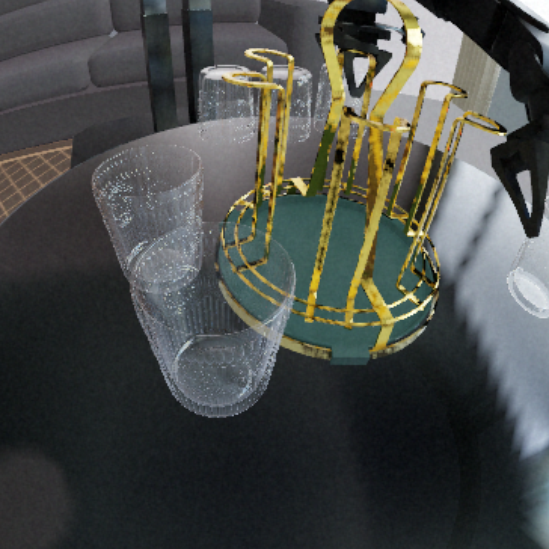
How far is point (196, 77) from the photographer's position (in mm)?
765

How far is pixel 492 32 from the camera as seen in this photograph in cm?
32.4

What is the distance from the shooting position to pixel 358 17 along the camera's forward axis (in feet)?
1.280

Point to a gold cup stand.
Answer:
(331,251)

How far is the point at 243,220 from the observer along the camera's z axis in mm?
351

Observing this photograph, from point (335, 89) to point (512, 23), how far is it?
0.252 m

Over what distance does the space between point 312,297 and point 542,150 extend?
226mm

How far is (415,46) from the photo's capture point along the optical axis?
16.7 cm

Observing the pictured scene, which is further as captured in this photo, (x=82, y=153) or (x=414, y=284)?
(x=82, y=153)

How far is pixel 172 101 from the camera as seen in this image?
0.782m

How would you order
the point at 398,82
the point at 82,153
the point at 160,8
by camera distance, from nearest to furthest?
1. the point at 398,82
2. the point at 160,8
3. the point at 82,153

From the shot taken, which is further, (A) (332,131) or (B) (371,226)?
(A) (332,131)

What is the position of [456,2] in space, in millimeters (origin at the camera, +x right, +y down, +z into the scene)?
(236, -343, 347)

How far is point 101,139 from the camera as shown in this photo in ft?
3.082

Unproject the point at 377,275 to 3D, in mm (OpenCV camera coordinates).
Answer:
(91, -1, 320)

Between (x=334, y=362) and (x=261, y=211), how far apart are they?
17.7cm

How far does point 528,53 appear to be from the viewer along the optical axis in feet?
0.854

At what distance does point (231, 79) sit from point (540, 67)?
0.957 ft
